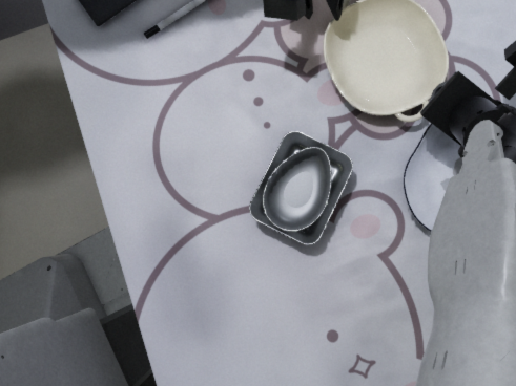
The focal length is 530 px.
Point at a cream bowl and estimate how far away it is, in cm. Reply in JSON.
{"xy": [367, 48], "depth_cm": 79.2}
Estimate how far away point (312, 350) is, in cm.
72.2
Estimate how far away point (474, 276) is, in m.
0.40
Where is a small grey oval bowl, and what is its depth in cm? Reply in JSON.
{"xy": [292, 192], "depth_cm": 73.6}
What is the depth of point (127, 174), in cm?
77.4
